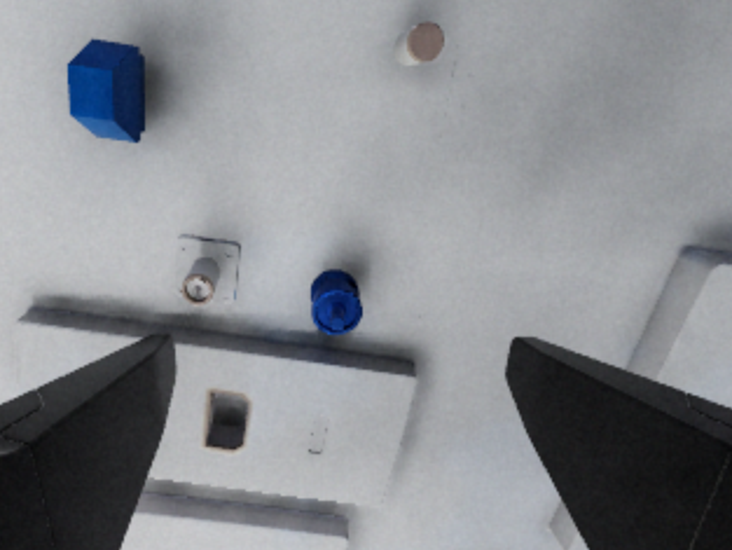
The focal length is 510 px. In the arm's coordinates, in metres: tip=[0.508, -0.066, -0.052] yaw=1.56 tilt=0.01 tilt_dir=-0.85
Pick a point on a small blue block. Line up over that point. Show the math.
Small blue block: pixel (113, 87)
Spot straight below the gripper: (336, 326)
Offset right in the picture ~ -0.048 m
Offset up in the picture ~ 0.054 m
Picture right, in the arm's axes = (cos(yaw), sin(yaw)) = (cos(1.56), sin(1.56)) = (0.011, 1.000)
Picture up, in the arm's axes = (-sin(yaw), cos(yaw)) = (-1.000, 0.011)
Move = offset right * picture right + offset up * picture up = -0.048 * (0.011, 1.000) + 0.054 * (-1.000, 0.011) = (-0.055, -0.047) m
Target = tip + move = (0.508, -0.066) + (-0.055, -0.047) = (0.453, -0.113) m
Length of the move = sqrt((-0.055)**2 + (-0.047)**2) = 0.072 m
Lined up before the move (within 0.02 m)? 0.072 >= 0.02, so no
